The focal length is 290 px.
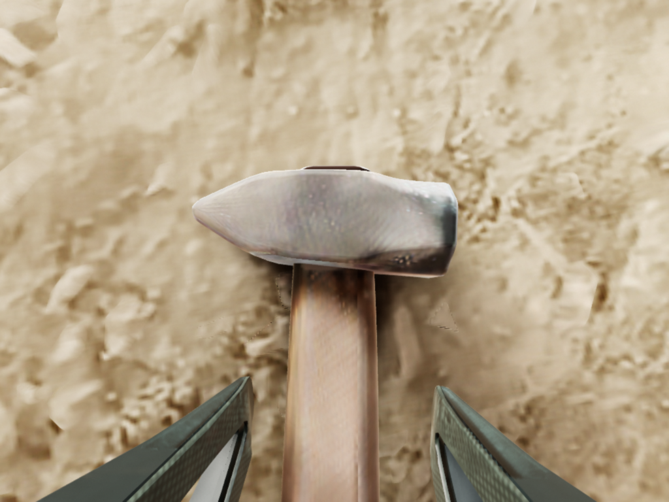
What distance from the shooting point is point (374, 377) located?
0.085 m

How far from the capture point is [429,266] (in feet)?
0.272

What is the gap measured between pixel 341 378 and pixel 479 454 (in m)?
0.037

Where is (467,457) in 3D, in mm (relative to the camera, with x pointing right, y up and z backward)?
(28, -44, -62)

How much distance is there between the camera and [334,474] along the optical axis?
79mm

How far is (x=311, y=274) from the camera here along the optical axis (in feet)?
0.286

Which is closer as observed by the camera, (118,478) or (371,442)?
(118,478)

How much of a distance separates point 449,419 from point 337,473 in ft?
0.111

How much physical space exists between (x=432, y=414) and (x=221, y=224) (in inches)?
3.37

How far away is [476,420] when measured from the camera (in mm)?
69

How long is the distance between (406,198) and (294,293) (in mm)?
43

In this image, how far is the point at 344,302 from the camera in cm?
8.5

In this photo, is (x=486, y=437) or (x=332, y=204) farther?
(x=332, y=204)

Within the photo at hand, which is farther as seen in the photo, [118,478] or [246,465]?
[246,465]

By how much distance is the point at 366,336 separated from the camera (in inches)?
3.34

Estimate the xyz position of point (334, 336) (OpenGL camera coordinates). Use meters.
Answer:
(0.000, -0.025, -0.084)

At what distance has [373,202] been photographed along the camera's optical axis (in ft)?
0.267
